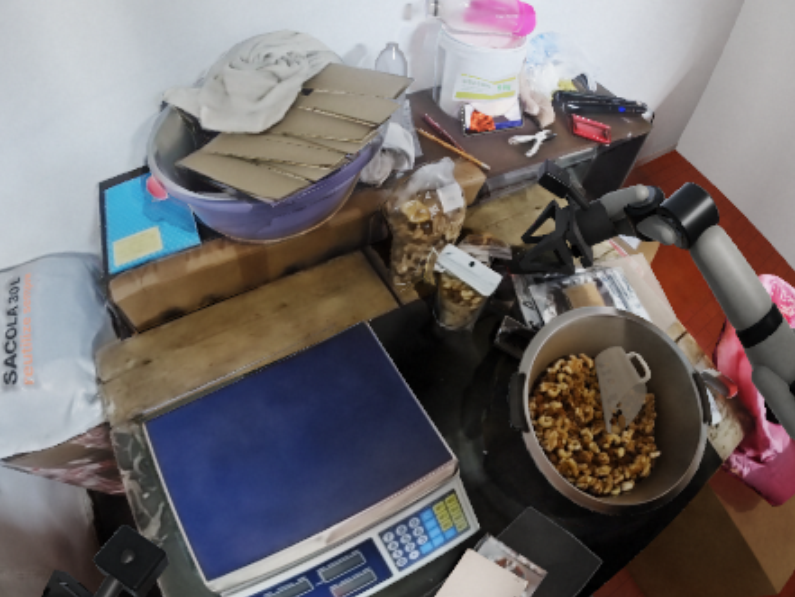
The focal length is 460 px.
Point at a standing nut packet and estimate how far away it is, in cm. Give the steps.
Position in the image: (462, 284)
Opposite edges: (432, 277), (484, 308)
Apparent span = sqrt((484 - 432)^2 + (308 - 277)^2) = 61 px
Real span ≈ 9.5 cm
Depth = focal length * real span / apparent span = 460 * 9.5 / 61 = 71.6 cm
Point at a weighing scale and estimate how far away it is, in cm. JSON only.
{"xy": [347, 448], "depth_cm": 50.3}
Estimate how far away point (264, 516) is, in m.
0.448
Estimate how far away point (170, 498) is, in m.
0.448
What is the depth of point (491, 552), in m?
0.516
